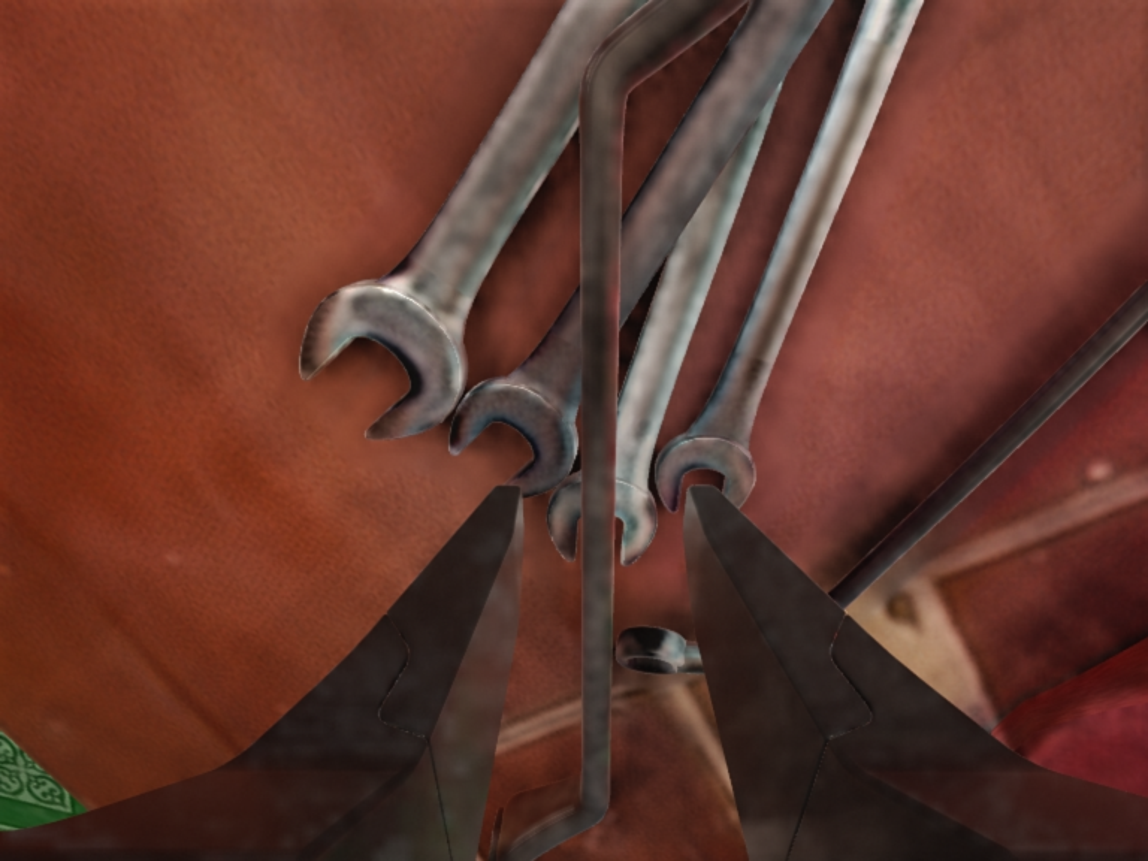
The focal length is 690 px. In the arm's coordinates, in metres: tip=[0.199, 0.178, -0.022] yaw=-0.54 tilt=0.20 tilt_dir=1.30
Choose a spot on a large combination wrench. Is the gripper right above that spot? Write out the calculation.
Large combination wrench: pixel (437, 305)
Going straight down, the gripper lands at: (604, 489)
Offset right in the picture: about -0.031 m
Offset up in the picture: about 0.028 m
Picture right, in the arm's axes = (cos(yaw), sin(yaw)) = (cos(-0.54), sin(-0.54)) = (0.858, -0.514)
Picture up, in the arm's axes = (-sin(yaw), cos(yaw)) = (0.514, 0.858)
Move = offset right * picture right + offset up * picture up = -0.031 * (0.858, -0.514) + 0.028 * (0.514, 0.858) = (-0.012, 0.040) m
New position = tip + move = (0.199, 0.178) + (-0.012, 0.040) = (0.187, 0.218) m
Distance to move = sqrt((-0.012)^2 + 0.040^2) = 0.042 m
Lined up (within 0.02 m)? 0.042 >= 0.02, so no
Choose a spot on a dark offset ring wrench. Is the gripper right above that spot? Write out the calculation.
Dark offset ring wrench: pixel (616, 54)
Going straight down, the gripper lands at: (604, 489)
Offset right in the picture: about 0.001 m
Offset up in the picture: about 0.067 m
Picture right, in the arm's axes = (cos(yaw), sin(yaw)) = (cos(-0.54), sin(-0.54)) = (0.858, -0.514)
Picture up, in the arm's axes = (-sin(yaw), cos(yaw)) = (0.514, 0.858)
Move = offset right * picture right + offset up * picture up = 0.001 * (0.858, -0.514) + 0.067 * (0.514, 0.858) = (0.035, 0.057) m
New position = tip + move = (0.199, 0.178) + (0.035, 0.057) = (0.234, 0.235) m
Distance to move = sqrt(0.035^2 + 0.057^2) = 0.067 m
Lined up (within 0.02 m)? 0.067 >= 0.02, so no
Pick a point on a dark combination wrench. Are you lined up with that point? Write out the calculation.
Dark combination wrench: pixel (767, 65)
Going straight down, the gripper lands at: (604, 489)
Offset right in the picture: about 0.023 m
Offset up in the picture: about 0.066 m
Picture right, in the arm's axes = (cos(yaw), sin(yaw)) = (cos(-0.54), sin(-0.54)) = (0.858, -0.514)
Picture up, in the arm's axes = (-sin(yaw), cos(yaw)) = (0.514, 0.858)
Move = offset right * picture right + offset up * picture up = 0.023 * (0.858, -0.514) + 0.066 * (0.514, 0.858) = (0.054, 0.045) m
New position = tip + move = (0.199, 0.178) + (0.054, 0.045) = (0.253, 0.223) m
Distance to move = sqrt(0.054^2 + 0.045^2) = 0.070 m
Lined up (within 0.02 m)? 0.070 >= 0.02, so no
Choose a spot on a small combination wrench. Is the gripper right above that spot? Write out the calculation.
Small combination wrench: pixel (867, 54)
Going straight down, the gripper lands at: (604, 489)
Offset right in the picture: about 0.040 m
Offset up in the picture: about 0.068 m
Picture right, in the arm's axes = (cos(yaw), sin(yaw)) = (cos(-0.54), sin(-0.54)) = (0.858, -0.514)
Picture up, in the arm's axes = (-sin(yaw), cos(yaw)) = (0.514, 0.858)
Move = offset right * picture right + offset up * picture up = 0.040 * (0.858, -0.514) + 0.068 * (0.514, 0.858) = (0.069, 0.038) m
New position = tip + move = (0.199, 0.178) + (0.069, 0.038) = (0.268, 0.216) m
Distance to move = sqrt(0.069^2 + 0.038^2) = 0.079 m
Lined up (within 0.02 m)? 0.079 >= 0.02, so no
